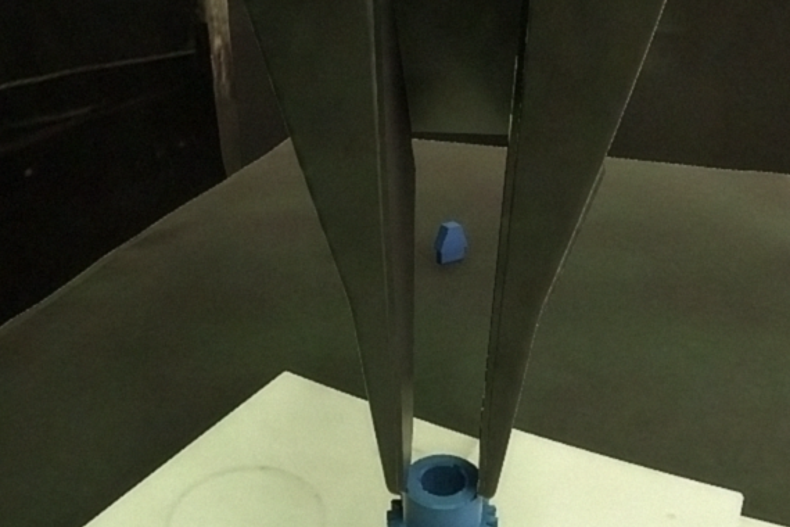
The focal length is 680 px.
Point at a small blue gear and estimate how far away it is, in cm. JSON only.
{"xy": [445, 487], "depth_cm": 12.9}
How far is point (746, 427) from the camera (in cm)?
30.1
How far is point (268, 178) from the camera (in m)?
0.618
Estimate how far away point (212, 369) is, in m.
0.335
